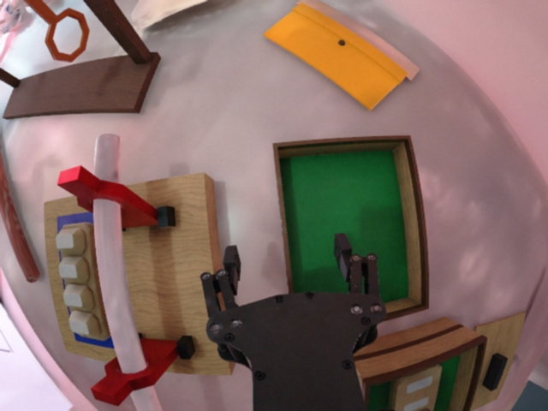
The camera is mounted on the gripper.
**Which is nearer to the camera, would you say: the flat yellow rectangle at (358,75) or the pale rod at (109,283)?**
pale rod

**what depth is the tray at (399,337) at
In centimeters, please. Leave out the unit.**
21.4

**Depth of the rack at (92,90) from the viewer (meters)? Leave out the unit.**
0.252

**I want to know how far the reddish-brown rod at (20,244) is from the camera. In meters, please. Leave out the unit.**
0.226

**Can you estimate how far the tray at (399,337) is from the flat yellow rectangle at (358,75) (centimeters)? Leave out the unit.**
30.3

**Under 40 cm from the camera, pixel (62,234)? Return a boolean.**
True

